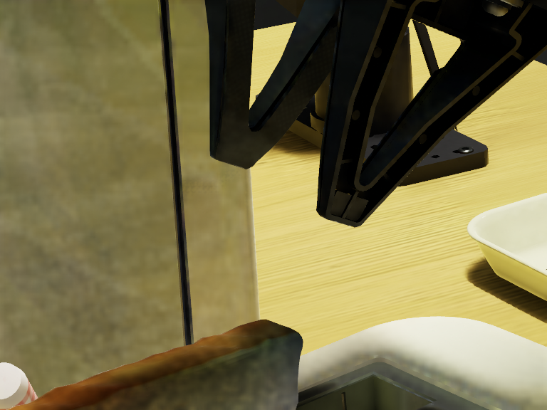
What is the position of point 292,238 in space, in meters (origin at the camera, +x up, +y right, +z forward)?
(-0.019, 0.011, 1.185)

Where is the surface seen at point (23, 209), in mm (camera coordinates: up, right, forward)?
(-2, -89, 756)

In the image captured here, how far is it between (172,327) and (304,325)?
10.97 inches

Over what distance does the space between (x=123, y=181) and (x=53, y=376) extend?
7.7 centimetres

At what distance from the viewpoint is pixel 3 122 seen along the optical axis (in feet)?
2.441

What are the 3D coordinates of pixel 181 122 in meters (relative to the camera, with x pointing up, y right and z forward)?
(0.030, -0.034, 0.772)

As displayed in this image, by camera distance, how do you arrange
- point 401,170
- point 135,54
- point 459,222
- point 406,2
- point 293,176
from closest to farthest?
point 406,2 → point 401,170 → point 135,54 → point 459,222 → point 293,176

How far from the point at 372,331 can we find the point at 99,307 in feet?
0.555

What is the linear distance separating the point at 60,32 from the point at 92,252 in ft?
0.274

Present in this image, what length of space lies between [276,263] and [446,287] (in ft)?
0.336

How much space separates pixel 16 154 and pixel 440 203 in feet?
1.662

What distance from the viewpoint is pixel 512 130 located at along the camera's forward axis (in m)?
1.334

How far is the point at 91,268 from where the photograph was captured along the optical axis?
2.538ft

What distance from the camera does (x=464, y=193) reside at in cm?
123.1

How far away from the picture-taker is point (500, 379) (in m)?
0.598

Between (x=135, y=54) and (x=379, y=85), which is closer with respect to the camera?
(x=379, y=85)

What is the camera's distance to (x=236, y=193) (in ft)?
2.591

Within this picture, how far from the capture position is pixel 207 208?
0.786 m

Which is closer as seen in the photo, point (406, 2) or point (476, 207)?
point (406, 2)

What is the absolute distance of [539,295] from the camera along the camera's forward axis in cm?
106.8

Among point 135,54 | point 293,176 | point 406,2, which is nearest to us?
point 406,2

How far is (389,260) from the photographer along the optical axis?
1141 mm

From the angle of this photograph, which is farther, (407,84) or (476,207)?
(407,84)
